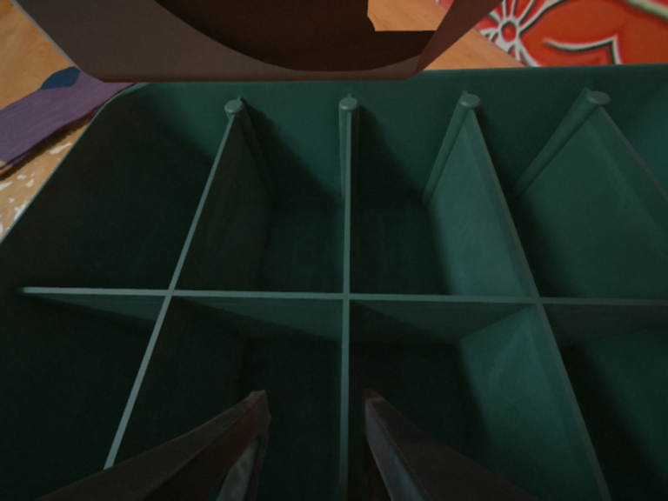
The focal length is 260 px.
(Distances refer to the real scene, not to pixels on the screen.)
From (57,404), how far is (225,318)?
0.070 meters

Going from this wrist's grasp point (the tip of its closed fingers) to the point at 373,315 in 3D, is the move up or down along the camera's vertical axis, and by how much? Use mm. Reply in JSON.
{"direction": "up", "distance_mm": 27}

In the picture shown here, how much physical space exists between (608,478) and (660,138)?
174 millimetres

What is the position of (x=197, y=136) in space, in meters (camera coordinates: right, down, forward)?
(-0.084, -0.071, 0.162)

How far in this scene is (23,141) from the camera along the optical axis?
248 mm

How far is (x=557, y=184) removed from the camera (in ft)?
0.485

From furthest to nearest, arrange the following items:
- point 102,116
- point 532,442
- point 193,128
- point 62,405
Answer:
1. point 193,128
2. point 102,116
3. point 62,405
4. point 532,442

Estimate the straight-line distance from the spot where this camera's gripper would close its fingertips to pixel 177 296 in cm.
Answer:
6.0

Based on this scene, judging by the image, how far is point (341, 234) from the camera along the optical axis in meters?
0.186

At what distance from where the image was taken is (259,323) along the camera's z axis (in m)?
0.121

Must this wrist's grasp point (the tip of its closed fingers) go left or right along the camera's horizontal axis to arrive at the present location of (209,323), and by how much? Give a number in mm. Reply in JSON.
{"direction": "left", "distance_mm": 47}

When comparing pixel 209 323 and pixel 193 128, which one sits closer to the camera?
pixel 209 323

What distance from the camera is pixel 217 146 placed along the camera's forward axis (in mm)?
167

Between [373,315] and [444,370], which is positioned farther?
[444,370]

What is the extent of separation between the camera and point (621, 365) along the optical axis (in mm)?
112

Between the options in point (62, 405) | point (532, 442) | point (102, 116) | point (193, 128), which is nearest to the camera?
point (532, 442)

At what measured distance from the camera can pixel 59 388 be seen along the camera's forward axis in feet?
0.342

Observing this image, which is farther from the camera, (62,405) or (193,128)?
(193,128)

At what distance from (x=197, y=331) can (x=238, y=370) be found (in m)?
0.051

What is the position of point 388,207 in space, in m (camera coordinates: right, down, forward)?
(0.041, -0.032, 0.196)

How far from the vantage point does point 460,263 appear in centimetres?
13.6

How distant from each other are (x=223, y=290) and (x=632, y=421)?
184 millimetres

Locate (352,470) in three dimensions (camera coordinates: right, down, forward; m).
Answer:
(0.009, 0.103, 0.123)

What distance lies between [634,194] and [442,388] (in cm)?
12.0

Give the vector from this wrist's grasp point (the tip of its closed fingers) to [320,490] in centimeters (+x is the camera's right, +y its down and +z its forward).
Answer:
(0.0, 5.8, 3.4)

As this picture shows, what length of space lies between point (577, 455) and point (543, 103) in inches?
6.17

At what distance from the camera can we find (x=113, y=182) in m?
0.130
